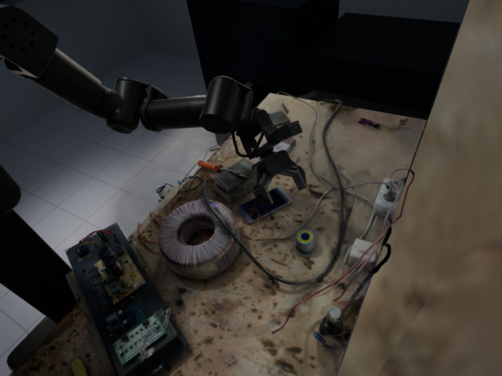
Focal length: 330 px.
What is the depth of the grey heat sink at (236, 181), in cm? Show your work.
Physical size ≈ 9.9 cm
Endpoints: (228, 168), (245, 194)
Size in the image = √((245 - 228)² + (194 - 168)²) = 31 px
Distance from the camera = focal length × physical size / size in the image = 330 × 9.9 / 31 = 105.4 cm
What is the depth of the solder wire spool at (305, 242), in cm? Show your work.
Physical size ≈ 6.4 cm
Endpoints: (305, 229), (305, 253)
Size in the image = 253 - 229 = 24 px
Distance from the camera = focal length × physical size / size in the image = 330 × 6.4 / 24 = 88.0 cm
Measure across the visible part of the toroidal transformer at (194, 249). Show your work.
Physical size ≈ 20.5 cm
Endpoints: (170, 213), (213, 276)
Size in the image = √((213 - 170)² + (276 - 213)²) = 76 px
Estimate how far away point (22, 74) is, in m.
0.639
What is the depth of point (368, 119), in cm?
119.2
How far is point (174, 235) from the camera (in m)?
0.842
